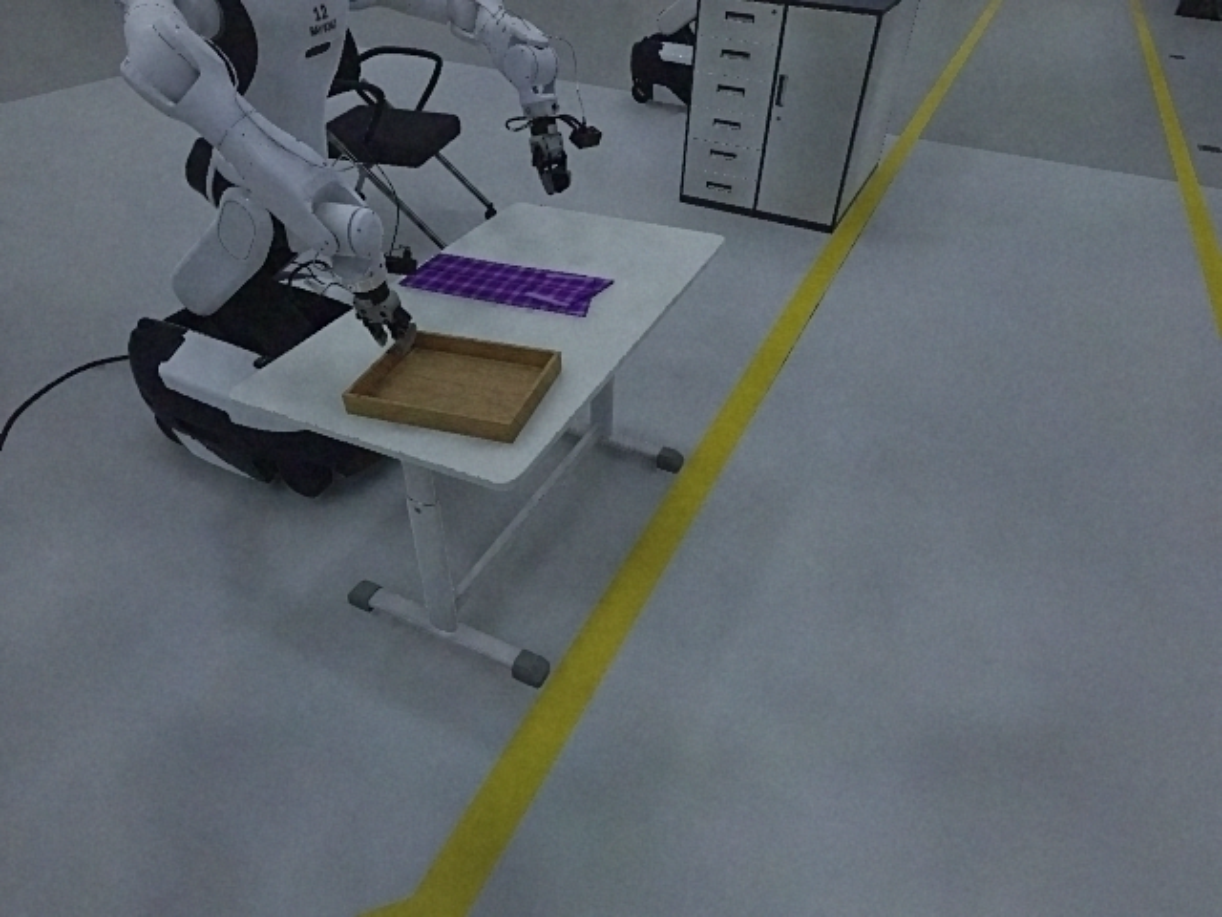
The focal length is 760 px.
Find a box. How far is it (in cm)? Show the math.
Position in the image: (424, 379)
Edges: (364, 371), (541, 398)
Span in the image = sqrt((541 - 364)^2 + (398 - 371)^2) = 179 px
Physical span: about 31.5 cm
Depth = focal length * physical span / span in the image = 760 * 31.5 / 179 = 133.7 cm
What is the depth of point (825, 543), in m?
1.959
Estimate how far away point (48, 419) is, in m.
2.252
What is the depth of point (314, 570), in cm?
183.4
